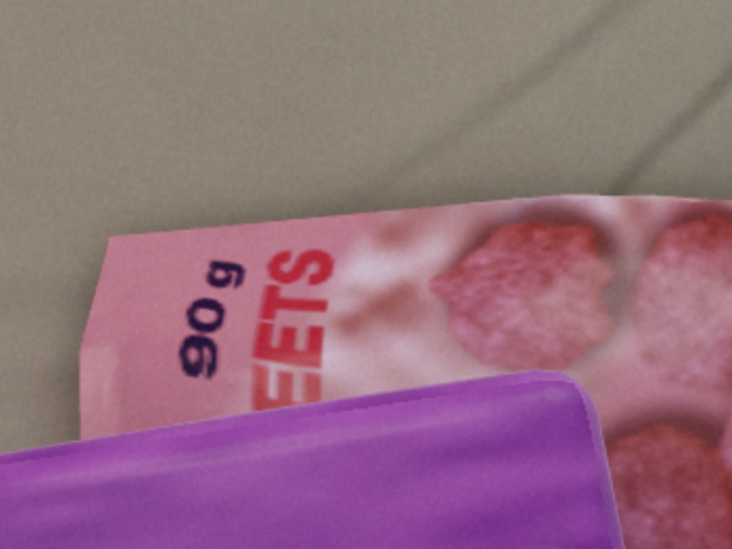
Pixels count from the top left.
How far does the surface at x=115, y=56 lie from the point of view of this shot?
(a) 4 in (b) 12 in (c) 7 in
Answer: (b)
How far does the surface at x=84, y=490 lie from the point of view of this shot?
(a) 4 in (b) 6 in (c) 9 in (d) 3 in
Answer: (b)
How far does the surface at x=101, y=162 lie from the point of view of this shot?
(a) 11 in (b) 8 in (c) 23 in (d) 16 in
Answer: (a)
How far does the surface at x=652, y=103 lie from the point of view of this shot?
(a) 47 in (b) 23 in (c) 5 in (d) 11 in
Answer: (d)
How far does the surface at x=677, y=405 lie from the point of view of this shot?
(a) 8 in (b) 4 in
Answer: (a)
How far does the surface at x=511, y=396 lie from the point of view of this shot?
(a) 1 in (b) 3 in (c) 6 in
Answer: (c)
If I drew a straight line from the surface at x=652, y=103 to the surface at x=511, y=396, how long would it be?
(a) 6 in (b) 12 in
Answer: (a)
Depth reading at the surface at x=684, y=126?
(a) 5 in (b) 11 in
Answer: (b)
